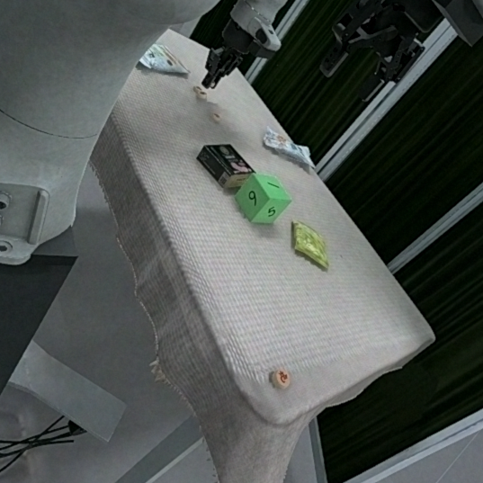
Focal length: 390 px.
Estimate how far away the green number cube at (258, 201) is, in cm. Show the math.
Physical size ≈ 9.9 cm
Edges: (246, 216), (278, 180)
Size in pixels = √((278 - 246)² + (216 - 180)²) = 48 px
Depth = focal length · physical size / size in pixels = 390 · 9.9 / 48 = 80.4 cm
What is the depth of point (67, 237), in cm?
45.4
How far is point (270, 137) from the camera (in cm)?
109.4
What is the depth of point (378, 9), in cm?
46.9
